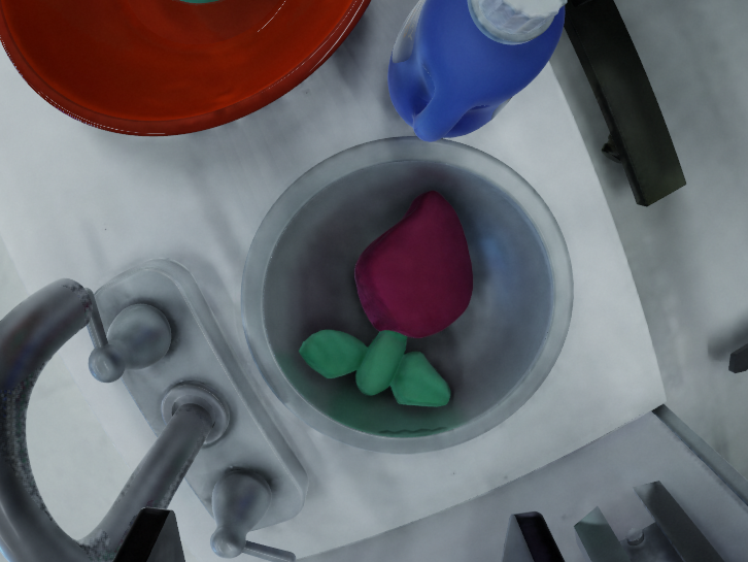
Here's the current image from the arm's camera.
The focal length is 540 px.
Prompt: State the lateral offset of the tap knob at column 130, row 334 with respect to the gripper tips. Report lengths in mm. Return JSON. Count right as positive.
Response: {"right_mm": -93}

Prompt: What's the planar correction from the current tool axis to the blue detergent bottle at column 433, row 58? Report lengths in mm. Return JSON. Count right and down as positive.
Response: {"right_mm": 26, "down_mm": -110}

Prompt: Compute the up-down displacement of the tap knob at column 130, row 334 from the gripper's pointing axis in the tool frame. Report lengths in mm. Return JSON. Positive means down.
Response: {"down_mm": -5}

